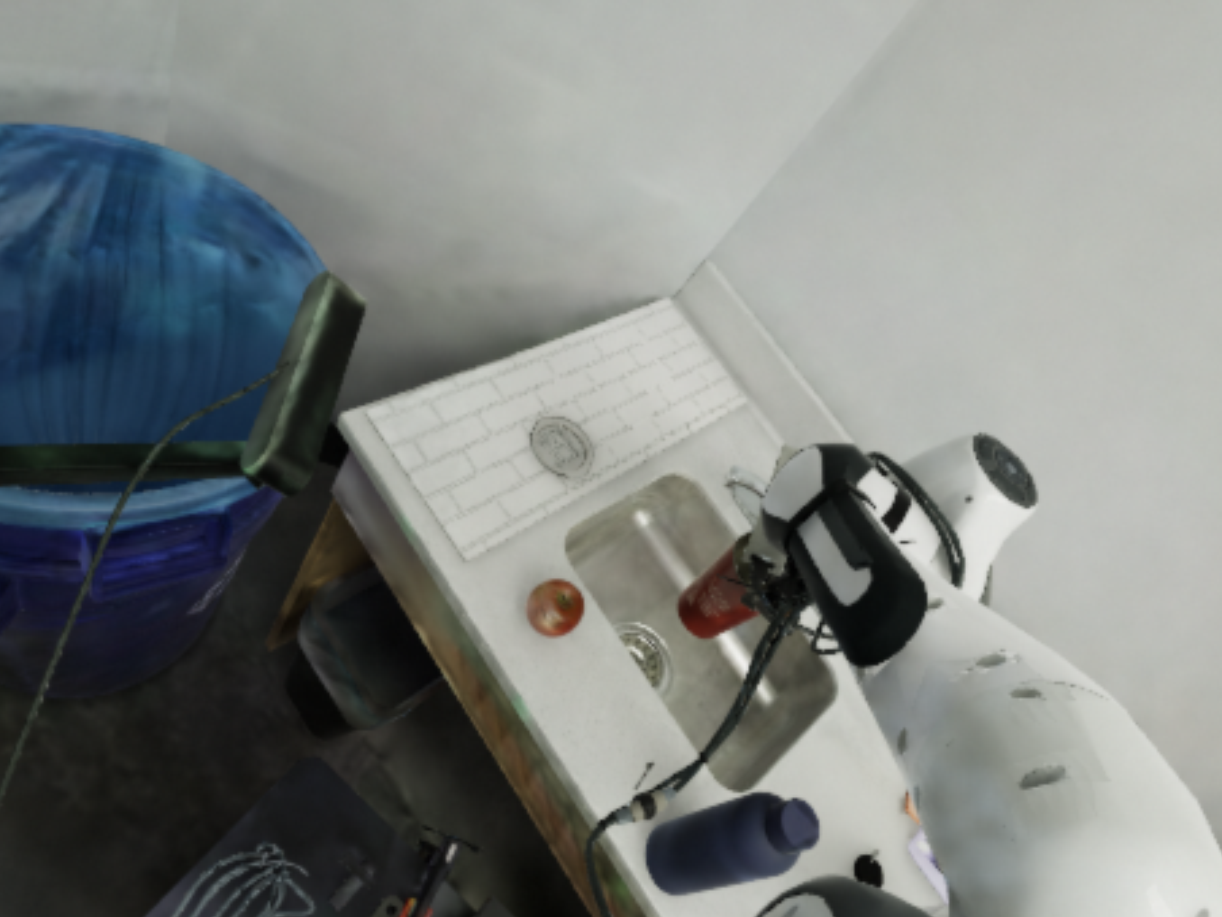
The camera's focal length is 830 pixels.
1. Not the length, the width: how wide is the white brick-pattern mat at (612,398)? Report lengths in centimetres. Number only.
21.8
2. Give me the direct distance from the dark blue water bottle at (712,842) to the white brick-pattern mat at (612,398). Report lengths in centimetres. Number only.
60.8
